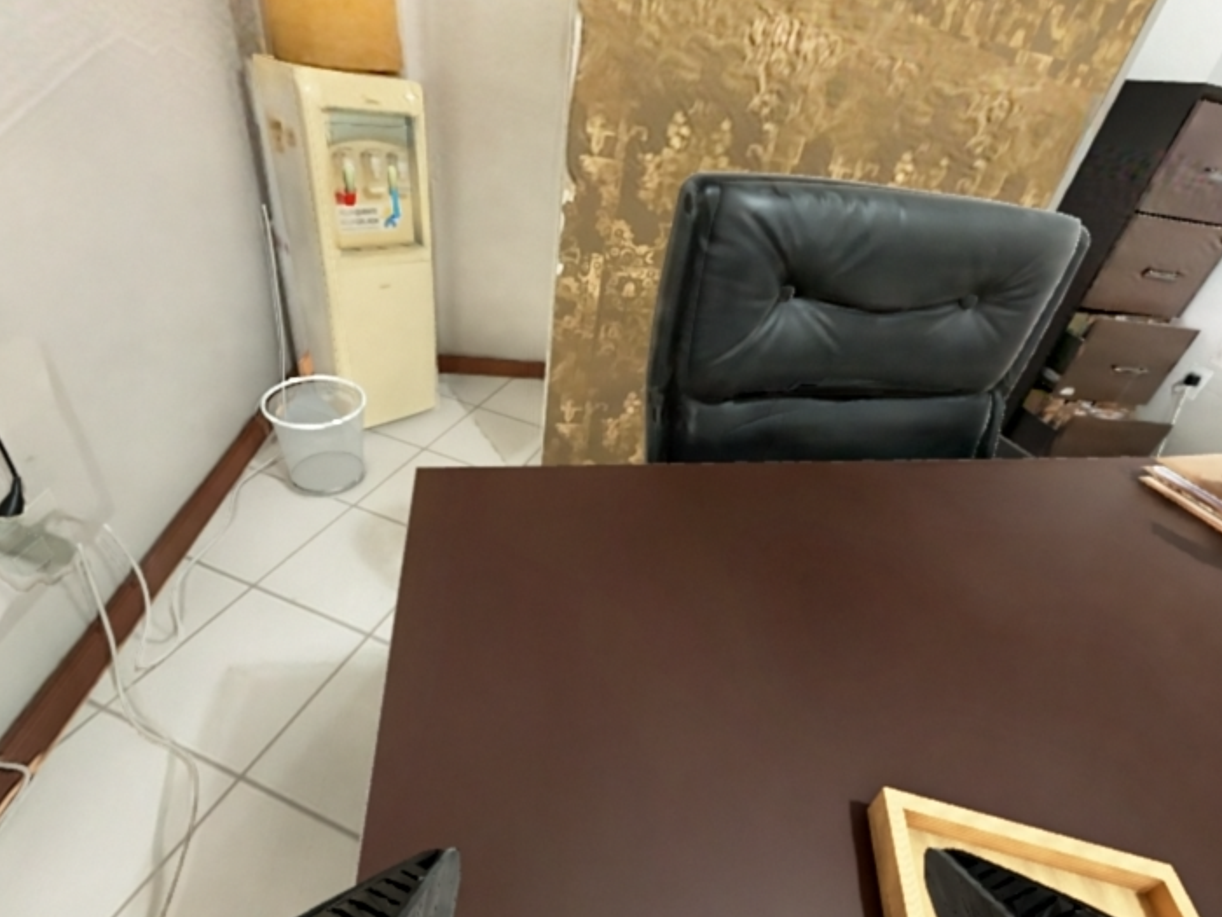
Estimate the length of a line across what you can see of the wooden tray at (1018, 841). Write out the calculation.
True size ≈ 13.4 cm
Opposite edges: (902, 809), (1162, 881)
Size in the image = √((1162 − 902)² + (881 − 809)²) = 270 px
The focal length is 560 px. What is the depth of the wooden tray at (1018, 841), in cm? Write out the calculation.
Distance from the camera = focal length × true size ÷ size in the image = 560 × 13.4 ÷ 270 = 27.8 cm
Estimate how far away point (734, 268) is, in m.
0.529
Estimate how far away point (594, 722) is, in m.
0.335
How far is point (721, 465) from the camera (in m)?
0.586
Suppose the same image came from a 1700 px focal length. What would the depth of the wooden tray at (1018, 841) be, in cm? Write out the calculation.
Distance from the camera = focal length × true size ÷ size in the image = 1700 × 13.4 ÷ 270 = 84.4 cm
